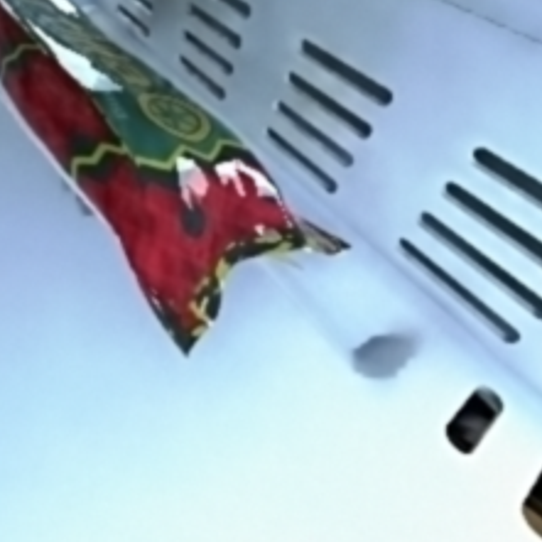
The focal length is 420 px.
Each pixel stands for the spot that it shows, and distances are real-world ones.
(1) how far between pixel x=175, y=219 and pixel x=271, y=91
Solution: 2.9 inches
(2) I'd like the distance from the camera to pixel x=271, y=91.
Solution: 5.2 inches
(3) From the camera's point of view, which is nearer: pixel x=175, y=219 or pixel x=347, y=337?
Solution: pixel x=175, y=219
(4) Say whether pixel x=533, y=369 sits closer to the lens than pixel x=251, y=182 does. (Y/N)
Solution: N
